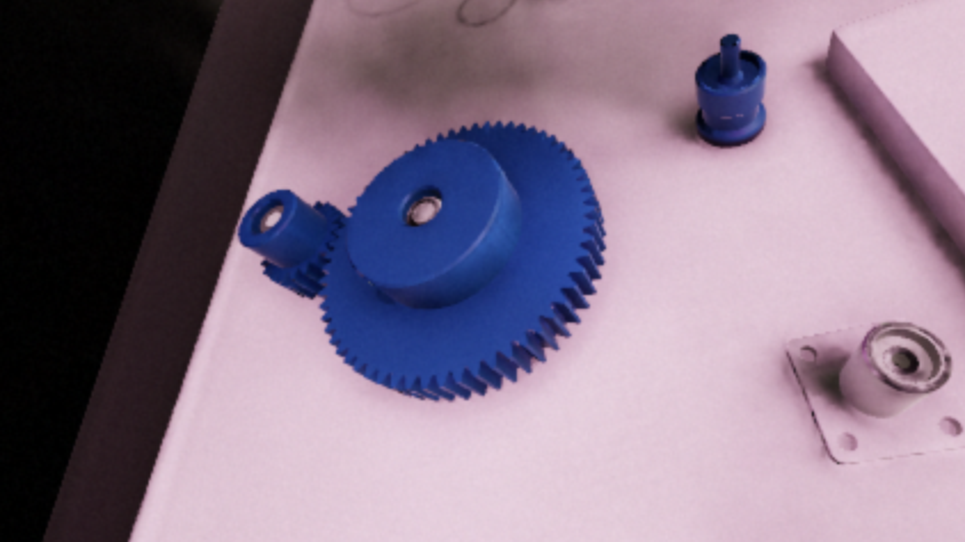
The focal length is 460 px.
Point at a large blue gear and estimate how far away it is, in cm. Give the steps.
Location: (469, 335)
Opposite edges: (342, 356), (587, 173)
Size in the image = sqrt((587 - 342)^2 + (356 - 173)^2) = 306 px
Physical size: about 5.9 cm
Distance from the camera = focal length * physical size / size in the image = 460 * 5.9 / 306 = 8.9 cm
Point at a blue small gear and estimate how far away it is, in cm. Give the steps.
Location: (280, 250)
Opposite edges: (240, 224), (327, 253)
Size in the image = sqrt((327 - 240)^2 + (253 - 224)^2) = 92 px
Physical size: about 2.0 cm
Distance from the camera = focal length * physical size / size in the image = 460 * 2.0 / 92 = 10.0 cm
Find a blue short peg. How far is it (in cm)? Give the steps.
Location: (721, 101)
Opposite edges: (730, 34), (730, 148)
Size in the image = 148 - 34 = 114 px
Physical size: about 2.2 cm
Distance from the camera = focal length * physical size / size in the image = 460 * 2.2 / 114 = 8.9 cm
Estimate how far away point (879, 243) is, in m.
0.076
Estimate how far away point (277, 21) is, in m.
0.230
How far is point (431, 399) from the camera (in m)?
0.085
